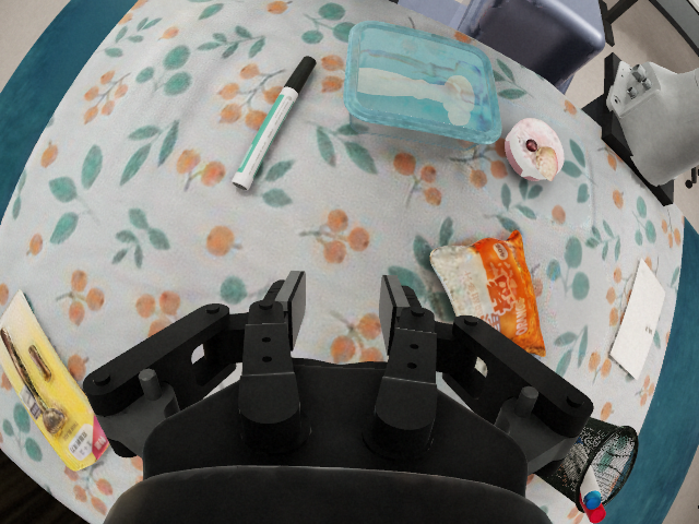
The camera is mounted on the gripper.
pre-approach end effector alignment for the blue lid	7.2 centimetres to the right, 11.8 centimetres up
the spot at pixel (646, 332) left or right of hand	Right
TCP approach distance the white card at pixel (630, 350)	11.5 centimetres
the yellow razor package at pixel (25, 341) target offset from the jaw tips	32.9 centimetres to the left, 8.2 centimetres down, 3.9 centimetres forward
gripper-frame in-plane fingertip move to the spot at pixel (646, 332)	40.4 centimetres to the right, 12.6 centimetres down
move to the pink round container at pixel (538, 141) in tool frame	19.3 centimetres to the right, 9.0 centimetres up, 16.3 centimetres forward
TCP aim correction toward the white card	36.3 centimetres to the right, 14.1 centimetres down
